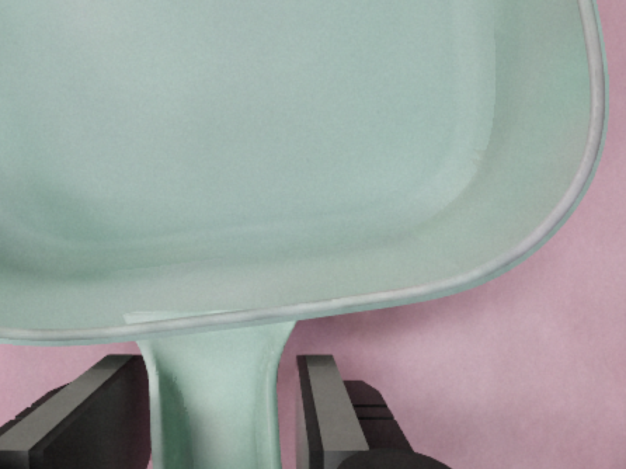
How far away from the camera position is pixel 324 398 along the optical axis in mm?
61

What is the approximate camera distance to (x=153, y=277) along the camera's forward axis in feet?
0.303

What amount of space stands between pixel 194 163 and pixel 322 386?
2.38 inches

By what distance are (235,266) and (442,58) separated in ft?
0.218

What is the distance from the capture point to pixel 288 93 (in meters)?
0.102

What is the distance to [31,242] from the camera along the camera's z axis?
99mm

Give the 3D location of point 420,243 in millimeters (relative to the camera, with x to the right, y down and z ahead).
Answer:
(22, 2, 93)

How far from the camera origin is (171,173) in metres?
0.101

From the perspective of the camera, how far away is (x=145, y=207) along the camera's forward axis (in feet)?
0.332

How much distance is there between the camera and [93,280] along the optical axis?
0.306 ft

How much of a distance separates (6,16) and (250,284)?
0.272 feet

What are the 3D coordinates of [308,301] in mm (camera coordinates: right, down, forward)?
(-1, 11, 73)

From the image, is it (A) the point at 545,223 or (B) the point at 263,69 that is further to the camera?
(B) the point at 263,69

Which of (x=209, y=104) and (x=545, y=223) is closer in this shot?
(x=545, y=223)

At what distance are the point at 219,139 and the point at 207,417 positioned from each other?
0.196 ft

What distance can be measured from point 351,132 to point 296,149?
13 millimetres

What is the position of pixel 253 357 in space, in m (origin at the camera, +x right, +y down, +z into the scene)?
(-0.010, 0.021, 0.075)

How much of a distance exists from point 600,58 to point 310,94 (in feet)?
0.178

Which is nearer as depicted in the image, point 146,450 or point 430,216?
point 146,450

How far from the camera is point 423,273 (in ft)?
0.264

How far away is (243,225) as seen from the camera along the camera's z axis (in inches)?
4.05
